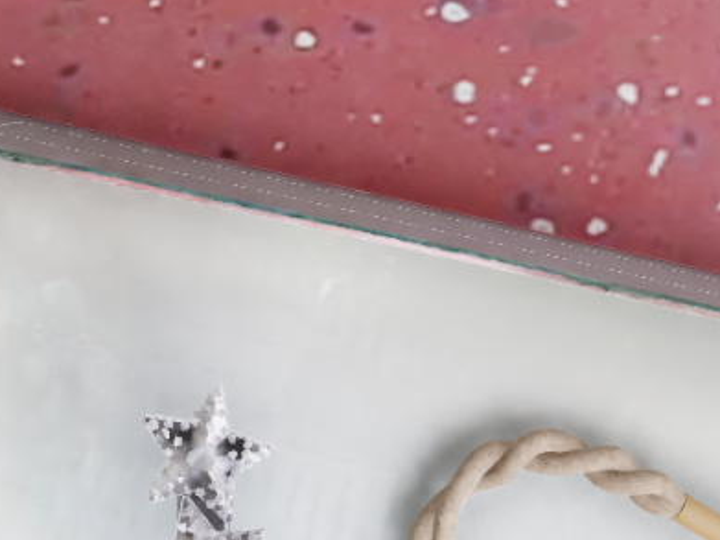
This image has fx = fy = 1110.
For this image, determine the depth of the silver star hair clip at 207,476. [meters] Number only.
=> 0.153
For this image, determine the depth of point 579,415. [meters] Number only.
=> 0.180
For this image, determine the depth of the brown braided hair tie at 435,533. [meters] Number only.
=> 0.178
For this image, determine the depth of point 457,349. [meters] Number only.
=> 0.179
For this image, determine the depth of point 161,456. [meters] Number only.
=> 0.186
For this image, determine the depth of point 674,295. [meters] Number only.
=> 0.142
